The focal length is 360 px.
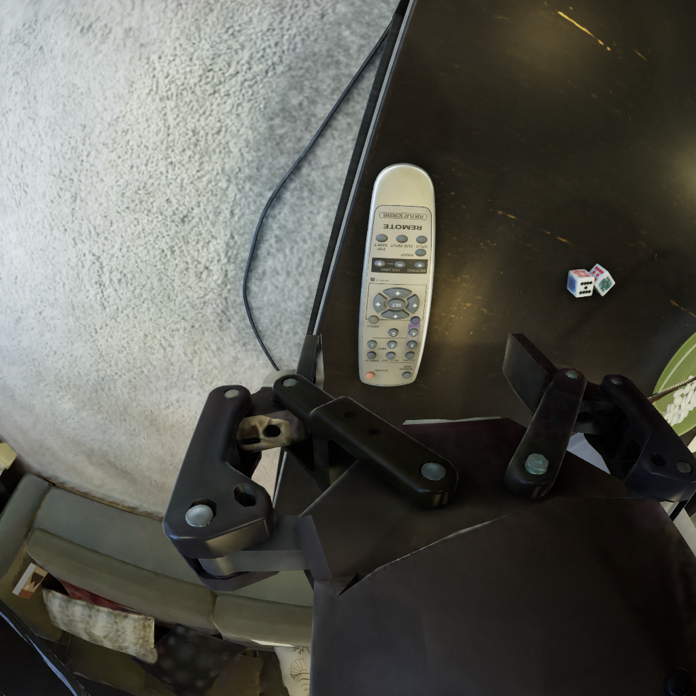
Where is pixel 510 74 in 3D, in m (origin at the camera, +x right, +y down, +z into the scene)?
(0.099, -0.166, 0.160)

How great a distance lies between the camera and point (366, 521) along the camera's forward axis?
6.8 centimetres

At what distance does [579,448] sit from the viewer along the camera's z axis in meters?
0.328

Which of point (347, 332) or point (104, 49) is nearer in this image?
point (347, 332)

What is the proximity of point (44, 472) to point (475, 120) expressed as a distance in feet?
6.052

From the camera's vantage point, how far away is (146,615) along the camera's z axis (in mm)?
1068

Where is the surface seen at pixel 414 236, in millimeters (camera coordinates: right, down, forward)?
(39, -65, 203)

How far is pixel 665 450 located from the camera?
0.236 ft

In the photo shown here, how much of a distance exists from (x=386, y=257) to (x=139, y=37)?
0.639 metres

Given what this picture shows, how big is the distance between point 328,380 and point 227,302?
1.568 ft

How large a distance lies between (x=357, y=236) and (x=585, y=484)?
7.68 inches

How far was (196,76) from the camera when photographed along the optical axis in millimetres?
445

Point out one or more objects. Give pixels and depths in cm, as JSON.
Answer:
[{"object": "silver remote controller", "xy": [388, 255], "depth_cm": 21.0}]

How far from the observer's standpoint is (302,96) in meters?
0.480

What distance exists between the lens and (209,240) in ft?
2.041

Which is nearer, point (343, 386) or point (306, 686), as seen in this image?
point (343, 386)

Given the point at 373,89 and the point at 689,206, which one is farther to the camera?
the point at 373,89

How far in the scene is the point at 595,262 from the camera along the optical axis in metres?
0.231
